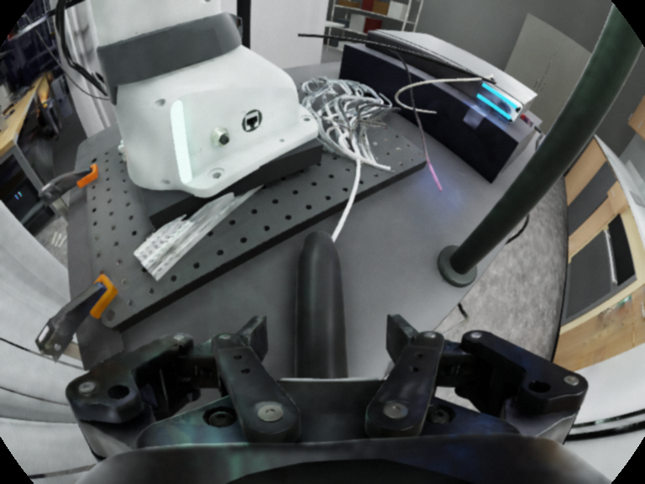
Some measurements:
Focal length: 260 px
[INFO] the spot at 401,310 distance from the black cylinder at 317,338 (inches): 4
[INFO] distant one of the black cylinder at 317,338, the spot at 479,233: spot at 479,233
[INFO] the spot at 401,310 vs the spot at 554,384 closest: spot at 554,384
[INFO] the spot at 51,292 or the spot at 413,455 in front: spot at 413,455
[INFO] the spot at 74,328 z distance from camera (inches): 6
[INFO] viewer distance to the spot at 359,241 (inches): 11
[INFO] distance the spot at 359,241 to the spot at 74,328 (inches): 12
